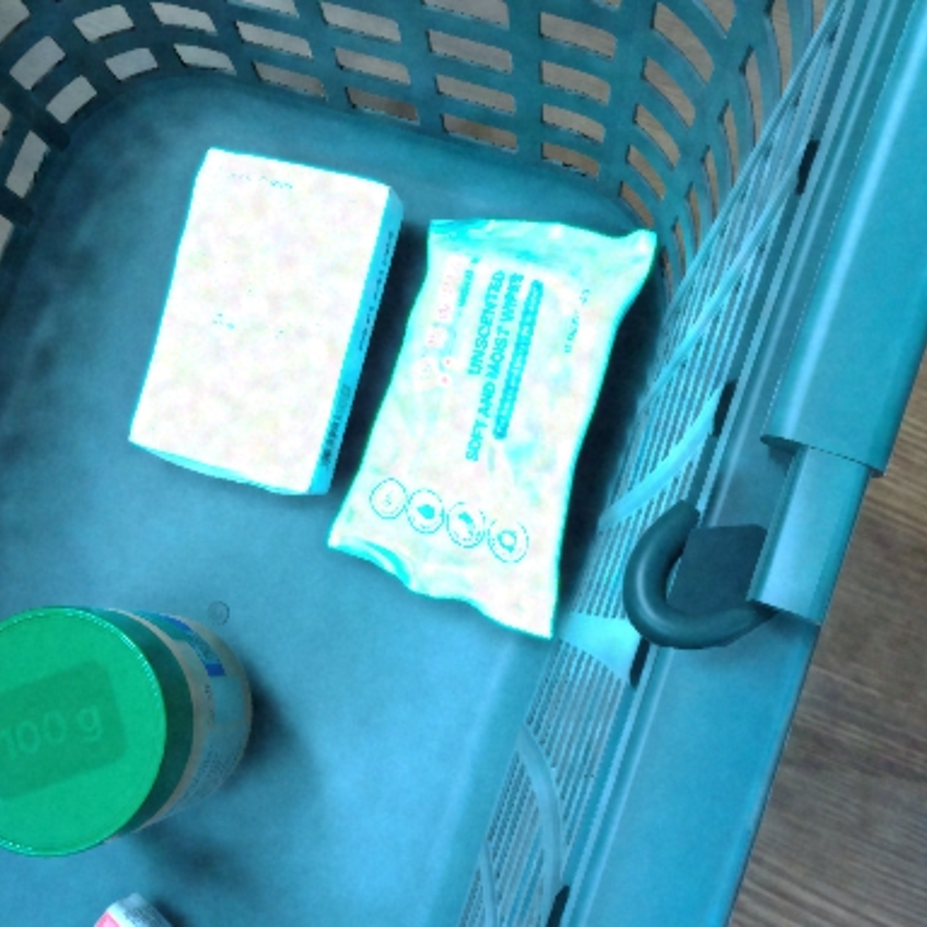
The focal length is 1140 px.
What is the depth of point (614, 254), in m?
0.361
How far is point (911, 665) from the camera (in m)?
0.385
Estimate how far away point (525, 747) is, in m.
0.331
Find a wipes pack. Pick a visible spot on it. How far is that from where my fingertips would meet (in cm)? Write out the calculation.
Where the fingertips would meet: pixel (547, 606), depth ≈ 8.6 cm
Wipes pack: pixel (440, 479), depth ≈ 36.4 cm
Ahead = object depth − fingertip depth = 36.4 − 8.6 = 27.8 cm
Right of the fingertips ≈ -0.5 cm
Down from the fingertips ≈ -0.6 cm
Straight-line distance = √(ahead² + right² + down²) = √(27.8² + (-0.5)² + (-0.6)²) = 27.8 cm
